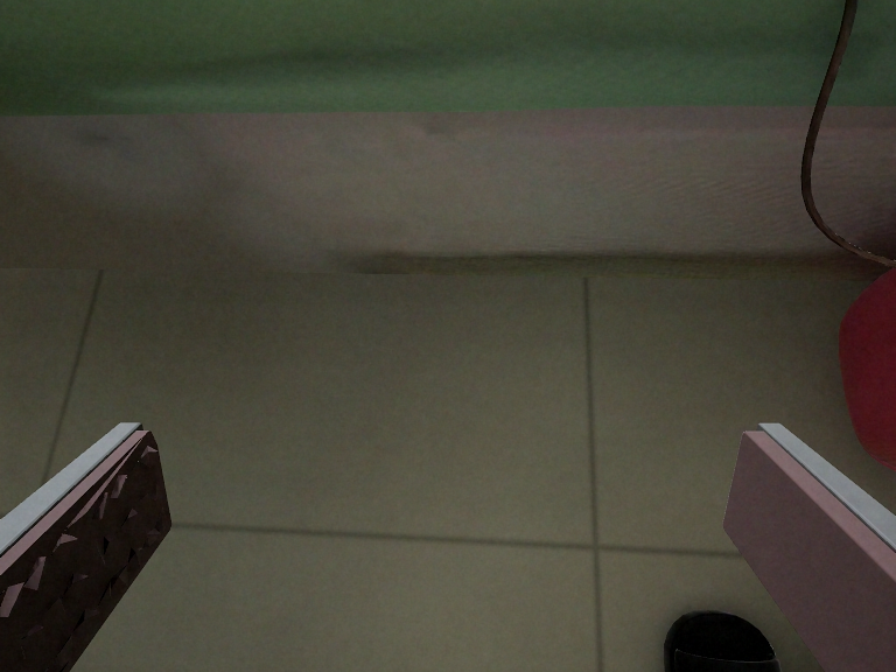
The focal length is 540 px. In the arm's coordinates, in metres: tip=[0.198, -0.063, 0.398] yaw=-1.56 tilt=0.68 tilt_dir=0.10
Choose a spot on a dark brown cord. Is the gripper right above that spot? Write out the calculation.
Dark brown cord: at (828, 82)
Where the gripper would land: (480, 508)
Error right in the image: about 0.167 m
Error up in the image: about 0.181 m
Image right, in the arm's axes = (cos(yaw), sin(yaw)) = (cos(-1.56), sin(-1.56)) = (0.011, -1.000)
Image up, in the arm's axes = (-sin(yaw), cos(yaw)) = (1.000, 0.011)
Move = error right * image right + error up * image up = 0.167 * (0.011, -1.000) + 0.181 * (1.000, 0.011) = (0.183, -0.165) m
Goal = tip + move = (0.198, -0.063) + (0.183, -0.165) = (0.381, -0.228) m
Distance to move = sqrt(0.183^2 + (-0.165)^2) = 0.246 m
Lined up (within 0.02 m)? 0.246 >= 0.02, so no
